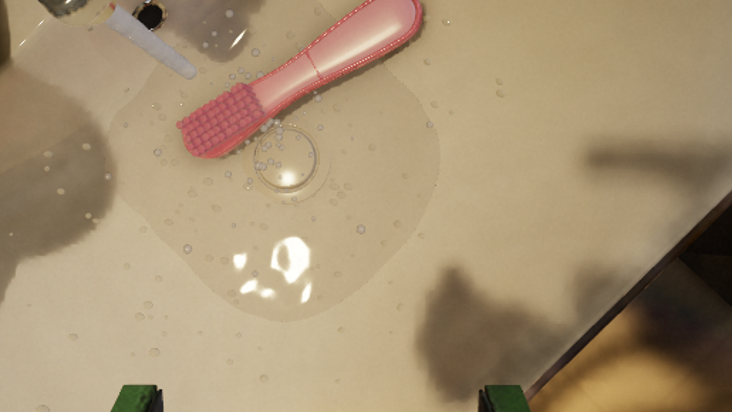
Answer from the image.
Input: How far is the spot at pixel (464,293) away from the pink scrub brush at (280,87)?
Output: ~16.8 centimetres
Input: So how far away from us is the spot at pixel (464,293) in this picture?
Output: ~39.5 centimetres
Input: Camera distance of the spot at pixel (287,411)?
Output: ~40.7 centimetres
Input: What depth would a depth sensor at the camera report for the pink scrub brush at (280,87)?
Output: ~42.9 centimetres
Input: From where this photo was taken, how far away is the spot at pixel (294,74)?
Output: ~42.7 centimetres
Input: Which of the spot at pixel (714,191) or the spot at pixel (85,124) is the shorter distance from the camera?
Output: the spot at pixel (714,191)
